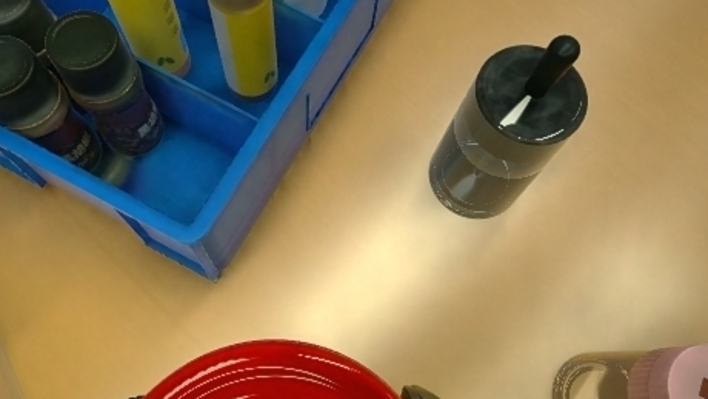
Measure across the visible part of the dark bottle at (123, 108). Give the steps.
Physical size ≈ 3.8 cm
Edges: (94, 122), (149, 96)
Apparent size = sqrt((149 - 94)^2 + (122 - 96)^2) = 61 px
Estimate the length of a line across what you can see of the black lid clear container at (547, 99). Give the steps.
Physical size ≈ 6.1 cm
Edges: (469, 89), (552, 158)
Apparent size = sqrt((552 - 469)^2 + (158 - 89)^2) = 108 px
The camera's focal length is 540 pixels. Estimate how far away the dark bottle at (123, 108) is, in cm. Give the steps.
Distance = focal length * physical size / apparent size = 540 * 3.8 / 61 = 33.6 cm
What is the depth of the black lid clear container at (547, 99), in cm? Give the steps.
Distance = focal length * physical size / apparent size = 540 * 6.1 / 108 = 30.5 cm
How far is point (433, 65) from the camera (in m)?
0.426
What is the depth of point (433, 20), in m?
0.438
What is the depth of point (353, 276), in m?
0.375
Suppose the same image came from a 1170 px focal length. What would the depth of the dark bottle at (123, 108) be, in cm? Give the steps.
Distance = focal length * physical size / apparent size = 1170 * 3.8 / 61 = 72.9 cm
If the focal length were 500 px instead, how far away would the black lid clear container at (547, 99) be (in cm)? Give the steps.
Distance = focal length * physical size / apparent size = 500 * 6.1 / 108 = 28.2 cm
